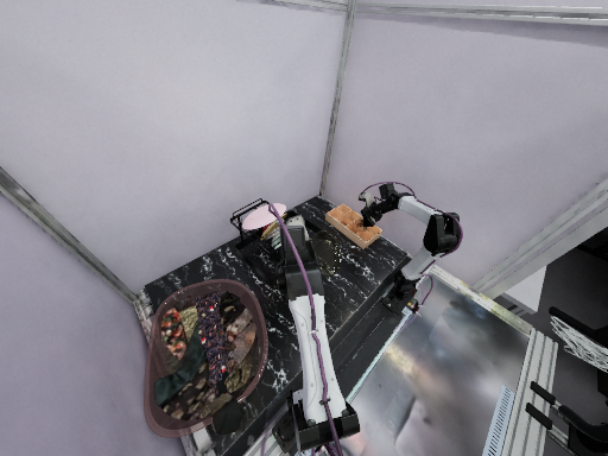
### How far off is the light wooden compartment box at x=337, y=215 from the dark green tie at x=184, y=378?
Straight line: 41.3 in.

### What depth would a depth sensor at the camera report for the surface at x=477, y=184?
Estimated at 33.1 in.

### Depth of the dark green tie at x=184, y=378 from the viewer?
Maybe 24.5 in.

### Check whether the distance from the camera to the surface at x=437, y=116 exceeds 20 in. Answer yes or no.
yes

